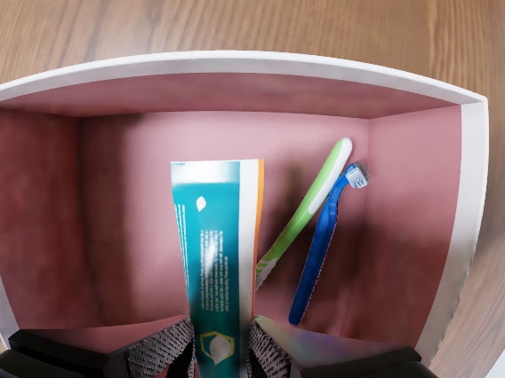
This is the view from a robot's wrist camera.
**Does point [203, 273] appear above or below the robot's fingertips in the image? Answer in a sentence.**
Point [203, 273] appears above the robot's fingertips in the image.

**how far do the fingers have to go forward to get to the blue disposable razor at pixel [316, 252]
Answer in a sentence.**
Along the gripper's pointing direction, the blue disposable razor at pixel [316, 252] lies ahead of the fingertips by 1.5 in.

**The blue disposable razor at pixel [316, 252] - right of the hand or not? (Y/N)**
Y

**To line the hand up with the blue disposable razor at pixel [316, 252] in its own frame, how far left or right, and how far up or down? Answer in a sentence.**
The alignment correction needed for the blue disposable razor at pixel [316, 252] in gripper coordinates is 2.0 in to the right and 0.9 in up.

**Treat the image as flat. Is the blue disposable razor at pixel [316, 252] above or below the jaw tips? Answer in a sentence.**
In the image, the blue disposable razor at pixel [316, 252] is above the jaw tips.

